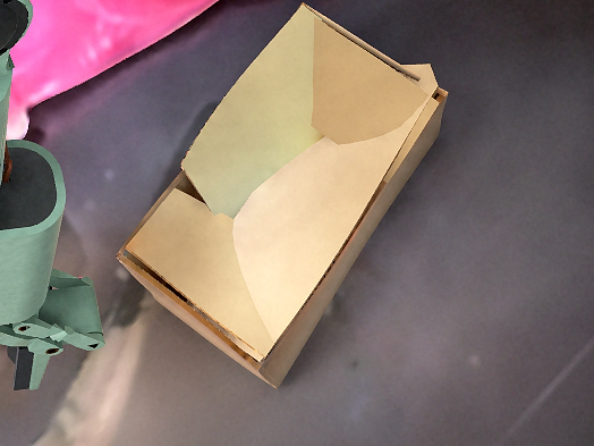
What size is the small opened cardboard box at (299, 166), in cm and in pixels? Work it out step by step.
Actual size ≈ 17.3 cm
Opposite edges: (192, 328), (377, 50)
Size in pixels = √((377 − 192)² + (328 − 50)²) = 334 px
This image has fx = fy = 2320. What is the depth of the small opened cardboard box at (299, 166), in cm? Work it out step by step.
Depth = focal length × actual size ÷ size in pixels = 2320 × 17.3 ÷ 334 = 120.2 cm
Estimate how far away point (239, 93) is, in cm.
119.2
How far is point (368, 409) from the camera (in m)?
1.277
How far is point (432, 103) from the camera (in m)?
1.190
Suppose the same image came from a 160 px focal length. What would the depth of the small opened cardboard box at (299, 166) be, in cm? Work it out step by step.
Depth = focal length × actual size ÷ size in pixels = 160 × 17.3 ÷ 334 = 8.3 cm
